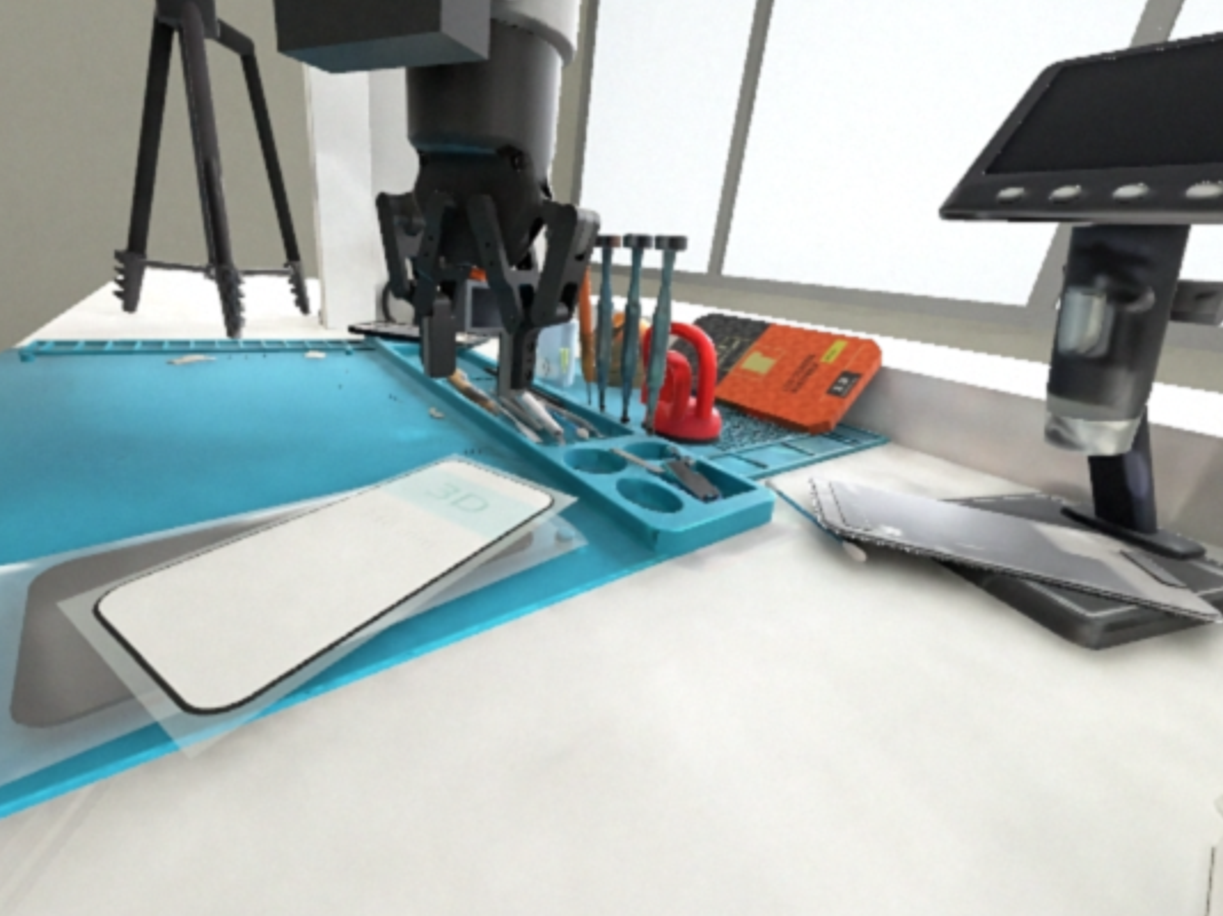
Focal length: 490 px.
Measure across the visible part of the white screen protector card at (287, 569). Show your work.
Physical size ≈ 14.7 cm
Edges: (123, 680), (459, 455)
Apparent size = √((459 − 123)² + (680 − 455)²) = 404 px
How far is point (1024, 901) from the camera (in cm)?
10.1
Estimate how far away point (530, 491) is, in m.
0.23
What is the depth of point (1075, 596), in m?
0.19
